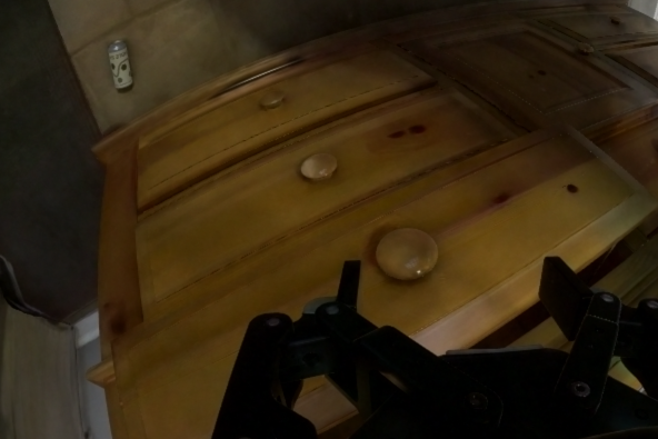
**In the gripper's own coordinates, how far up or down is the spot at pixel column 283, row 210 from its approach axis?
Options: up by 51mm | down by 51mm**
down by 51mm

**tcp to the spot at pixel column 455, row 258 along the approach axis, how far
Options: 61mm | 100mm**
100mm

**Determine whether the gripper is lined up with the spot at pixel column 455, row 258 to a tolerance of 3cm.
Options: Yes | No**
No

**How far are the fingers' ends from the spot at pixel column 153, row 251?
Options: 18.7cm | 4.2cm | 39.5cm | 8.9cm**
39.5cm

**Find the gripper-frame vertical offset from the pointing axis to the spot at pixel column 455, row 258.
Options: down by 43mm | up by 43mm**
down by 43mm

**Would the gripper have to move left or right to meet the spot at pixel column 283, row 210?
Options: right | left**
left

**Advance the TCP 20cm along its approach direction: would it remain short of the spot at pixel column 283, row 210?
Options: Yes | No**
Yes

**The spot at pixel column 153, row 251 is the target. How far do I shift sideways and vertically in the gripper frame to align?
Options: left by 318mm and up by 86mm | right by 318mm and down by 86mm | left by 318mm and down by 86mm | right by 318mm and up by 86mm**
left by 318mm and down by 86mm

